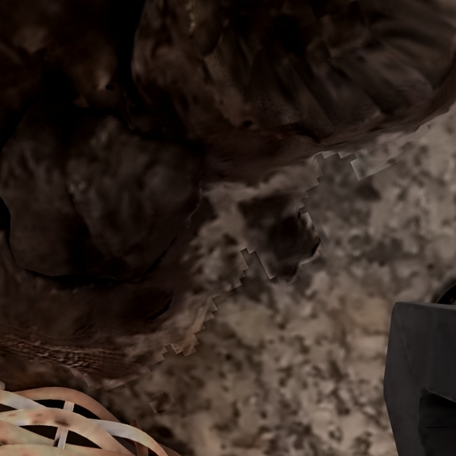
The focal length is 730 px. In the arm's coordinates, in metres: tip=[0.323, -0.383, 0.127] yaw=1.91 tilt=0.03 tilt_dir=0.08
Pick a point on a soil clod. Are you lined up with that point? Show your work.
Soil clod: pixel (119, 216)
Where the gripper would land: (151, 178)
Error right in the image ≈ -0.009 m
Error up in the image ≈ -0.010 m
Image right, in the arm's axes = (cos(yaw), sin(yaw)) = (cos(1.91), sin(1.91)) = (-0.333, 0.943)
Image up, in the arm's axes = (-sin(yaw), cos(yaw)) = (-0.943, -0.333)
Move = error right × image right + error up × image up = -0.009 × (-0.333, 0.943) + (-0.010) × (-0.943, -0.333) = (0.012, -0.005) m
Goal = tip + move = (0.323, -0.383) + (0.012, -0.005) = (0.335, -0.388) m
Length of the move = √(0.012² + (-0.005)²) = 0.013 m
Lined up (within 0.02 m)? 0.013 < 0.02, so yes
